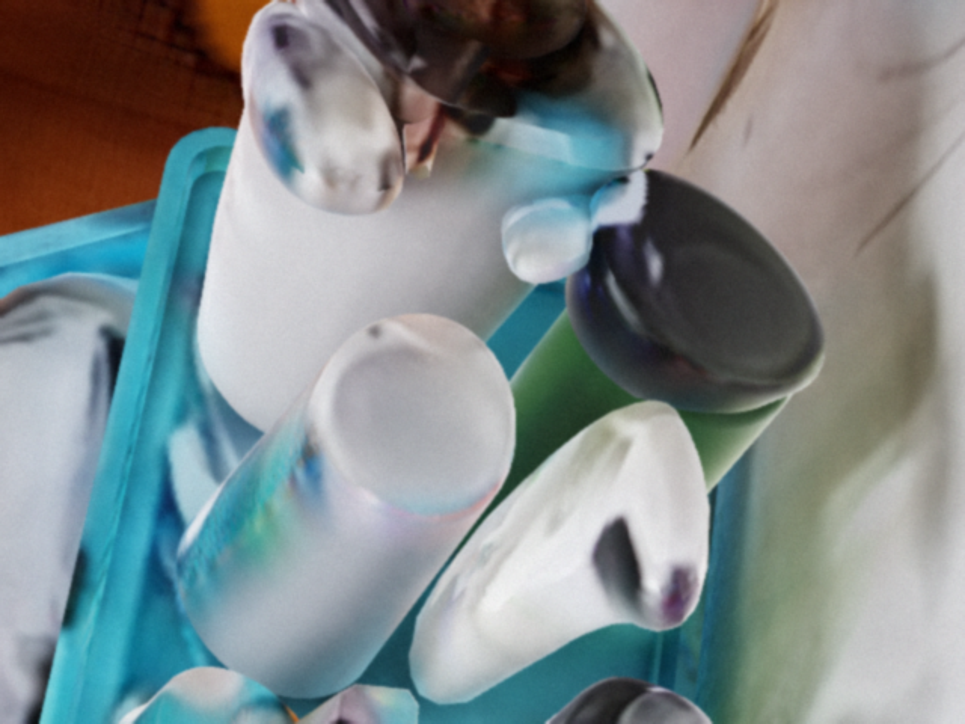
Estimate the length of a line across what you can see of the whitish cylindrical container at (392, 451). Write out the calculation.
True size ≈ 7.0 cm
Edges: (264, 435), (441, 568)
Size in pixels = √((441 − 264)² + (568 − 435)²) = 221 px
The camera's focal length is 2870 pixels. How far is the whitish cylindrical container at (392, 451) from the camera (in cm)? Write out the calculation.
Distance from the camera = focal length × true size / size in pixels = 2870 × 7.0 / 221 = 90.9 cm
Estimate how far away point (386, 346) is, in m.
0.858
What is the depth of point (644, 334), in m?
0.868
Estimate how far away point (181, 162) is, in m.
1.033
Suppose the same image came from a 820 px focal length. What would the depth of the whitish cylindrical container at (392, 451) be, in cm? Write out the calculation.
Distance from the camera = focal length × true size / size in pixels = 820 × 7.0 / 221 = 26.0 cm
